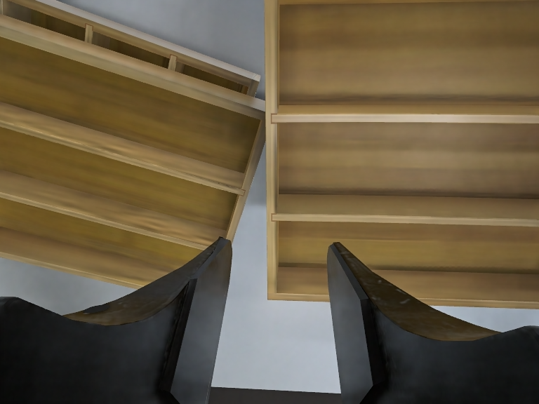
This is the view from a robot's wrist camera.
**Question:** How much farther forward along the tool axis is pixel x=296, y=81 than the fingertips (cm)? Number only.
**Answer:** 12.8

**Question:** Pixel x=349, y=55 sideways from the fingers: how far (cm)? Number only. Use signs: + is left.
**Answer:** -4.3

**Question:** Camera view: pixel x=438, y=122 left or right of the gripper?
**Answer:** right

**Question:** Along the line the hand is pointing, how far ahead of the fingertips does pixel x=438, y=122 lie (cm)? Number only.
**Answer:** 8.8

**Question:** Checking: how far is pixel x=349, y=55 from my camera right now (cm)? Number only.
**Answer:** 21.5

